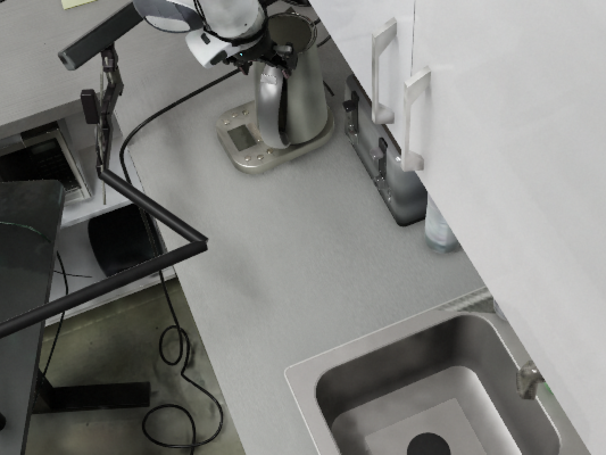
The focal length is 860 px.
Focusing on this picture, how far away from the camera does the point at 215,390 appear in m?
2.454

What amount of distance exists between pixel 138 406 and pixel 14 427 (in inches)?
37.95

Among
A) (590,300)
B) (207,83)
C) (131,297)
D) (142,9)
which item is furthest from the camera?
(131,297)

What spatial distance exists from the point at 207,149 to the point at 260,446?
0.638 m

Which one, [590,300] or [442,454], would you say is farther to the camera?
[442,454]

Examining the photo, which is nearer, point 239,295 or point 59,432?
point 239,295

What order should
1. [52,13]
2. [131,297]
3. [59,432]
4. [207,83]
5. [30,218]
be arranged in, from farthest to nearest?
[131,297] > [59,432] > [52,13] > [207,83] > [30,218]

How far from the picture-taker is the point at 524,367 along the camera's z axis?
1062 millimetres

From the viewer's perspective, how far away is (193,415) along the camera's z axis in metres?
2.417

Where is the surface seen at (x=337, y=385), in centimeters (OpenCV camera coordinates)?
(6.0, 27.9, 153.0)

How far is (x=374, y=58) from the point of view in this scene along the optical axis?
0.978 m

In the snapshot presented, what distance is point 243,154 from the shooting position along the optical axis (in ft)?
5.628

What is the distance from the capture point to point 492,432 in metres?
1.577

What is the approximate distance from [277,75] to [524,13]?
2.955 ft

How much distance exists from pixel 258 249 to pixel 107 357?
109.3 cm

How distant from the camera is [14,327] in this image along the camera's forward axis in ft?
4.144

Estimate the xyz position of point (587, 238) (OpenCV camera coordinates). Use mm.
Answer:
(233, 9, 705)

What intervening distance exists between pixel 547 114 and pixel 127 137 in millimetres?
1210

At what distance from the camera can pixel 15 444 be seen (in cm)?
141.8

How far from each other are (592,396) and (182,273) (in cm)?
93.8

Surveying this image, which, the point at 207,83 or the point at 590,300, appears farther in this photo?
the point at 207,83

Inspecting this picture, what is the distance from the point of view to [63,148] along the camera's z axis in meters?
2.042

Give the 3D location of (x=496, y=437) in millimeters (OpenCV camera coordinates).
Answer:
(353, 383, 1571)
